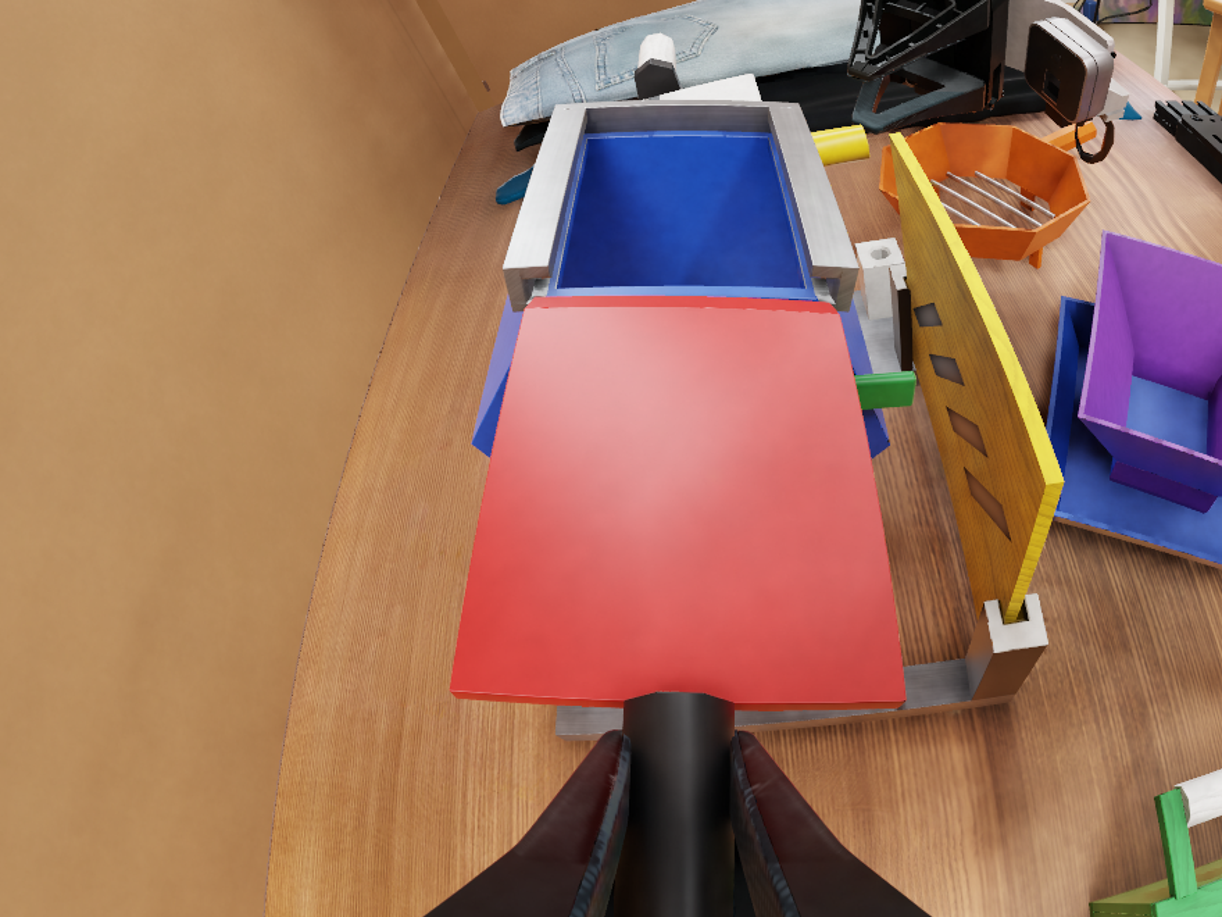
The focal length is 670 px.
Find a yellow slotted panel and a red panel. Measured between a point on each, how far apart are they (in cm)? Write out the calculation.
Yellow slotted panel: at (954, 349), depth ≈ 21.8 cm
Red panel: at (699, 588), depth ≈ 10.5 cm
Gap across the image ≈ 12.9 cm
Depth gap = 21.8 - 10.5 = 11.3 cm
Total distance = √(gap across the image² + depth gap²) = √(12.9² + 11.3²) = 17.1 cm
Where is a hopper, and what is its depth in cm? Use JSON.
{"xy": [1144, 320], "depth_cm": 27.3}
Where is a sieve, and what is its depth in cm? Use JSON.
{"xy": [981, 160], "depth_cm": 38.9}
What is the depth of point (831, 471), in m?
0.116
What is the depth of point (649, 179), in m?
0.210
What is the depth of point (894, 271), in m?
0.295
